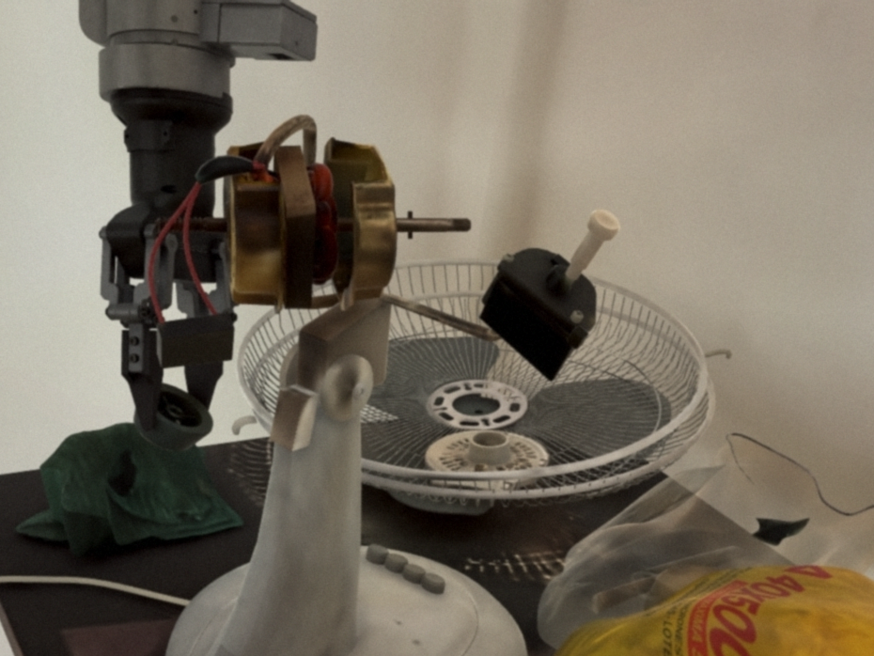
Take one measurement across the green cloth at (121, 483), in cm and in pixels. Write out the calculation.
True size ≈ 9.0 cm
Edge pixels: (110, 425), (132, 542)
Apparent size = √((132 − 110)² + (542 − 425)²) = 119 px
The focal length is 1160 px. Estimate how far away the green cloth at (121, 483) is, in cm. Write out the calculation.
Distance = focal length × true size ÷ apparent size = 1160 × 9.0 ÷ 119 = 87.7 cm
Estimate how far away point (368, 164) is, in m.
0.637
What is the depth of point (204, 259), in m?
0.712
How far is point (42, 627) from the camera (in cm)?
76.6
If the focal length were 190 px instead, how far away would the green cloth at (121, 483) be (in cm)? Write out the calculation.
Distance = focal length × true size ÷ apparent size = 190 × 9.0 ÷ 119 = 14.4 cm
